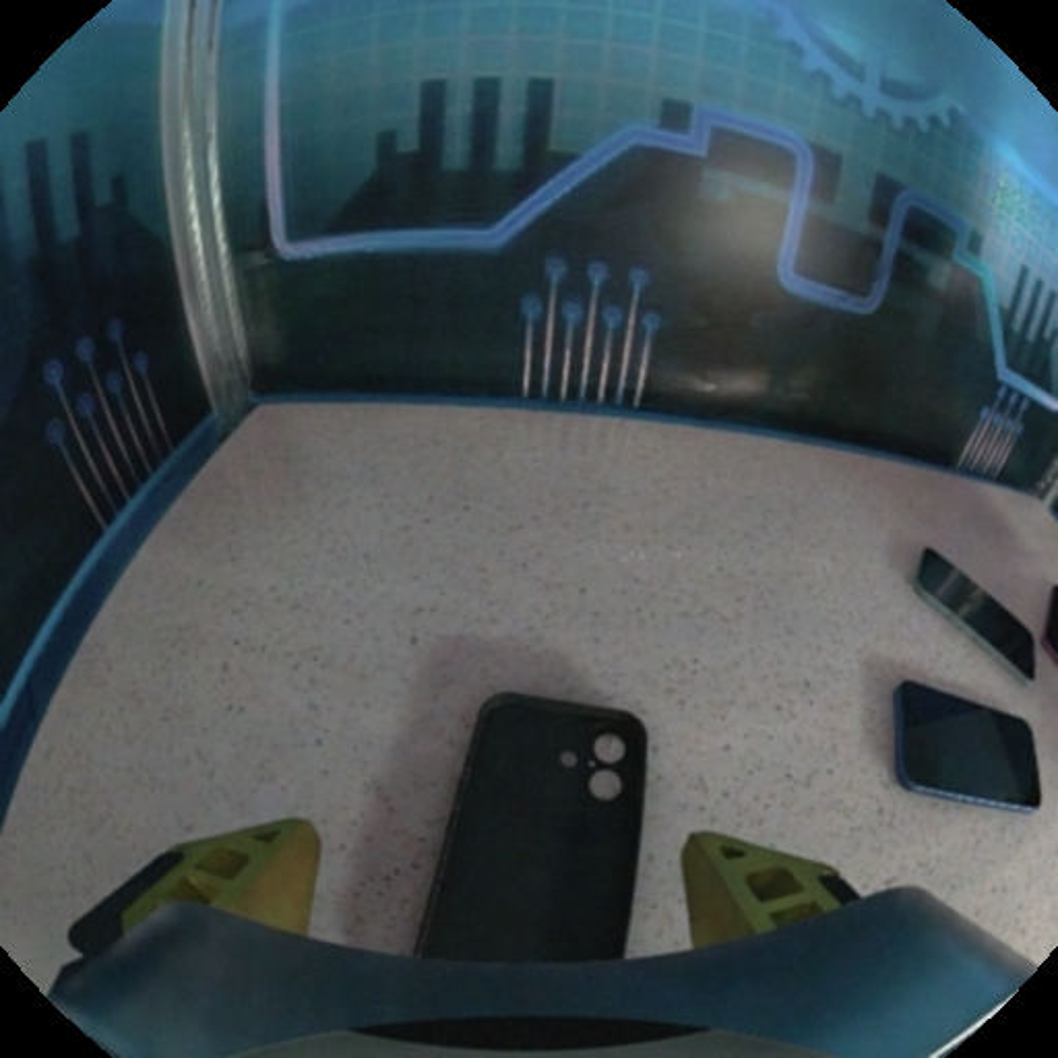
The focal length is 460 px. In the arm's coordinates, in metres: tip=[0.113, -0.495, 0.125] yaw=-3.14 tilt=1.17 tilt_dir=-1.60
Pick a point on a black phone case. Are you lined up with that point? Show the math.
Black phone case: at (515, 883)
Spot straight below the gripper: (496, 873)
Gap right in the picture: about 0.007 m
Gap up in the picture: about -0.003 m
Picture right, in the arm's axes = (cos(yaw), sin(yaw)) = (cos(-3.14), sin(-3.14)) = (-1.000, -0.002)
Picture up, in the arm's axes = (-sin(yaw), cos(yaw)) = (0.002, -1.000)
Move = gap right * picture right + gap up * picture up = 0.007 * (-1.000, -0.002) + (-0.003) * (0.002, -1.000) = (-0.007, 0.003) m
Goal = tip + move = (0.113, -0.495) + (-0.007, 0.003) = (0.106, -0.492) m
Distance to move = sqrt((-0.007)^2 + 0.003^2) = 0.008 m
Lined up (within 0.02 m)? 0.008 < 0.02, so yes
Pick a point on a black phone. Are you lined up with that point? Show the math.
Black phone: at (939, 759)
Spot straight below the gripper: (496, 873)
Gap right in the picture: about 0.238 m
Gap up in the picture: about 0.017 m
Picture right, in the arm's axes = (cos(yaw), sin(yaw)) = (cos(-3.14), sin(-3.14)) = (-1.000, -0.002)
Picture up, in the arm's axes = (-sin(yaw), cos(yaw)) = (0.002, -1.000)
Move = gap right * picture right + gap up * picture up = 0.238 * (-1.000, -0.002) + 0.017 * (0.002, -1.000) = (-0.238, -0.017) m
Goal = tip + move = (0.113, -0.495) + (-0.238, -0.017) = (-0.125, -0.512) m
Distance to move = sqrt((-0.238)^2 + (-0.017)^2) = 0.239 m
Lined up (within 0.02 m)? 0.239 >= 0.02, so no
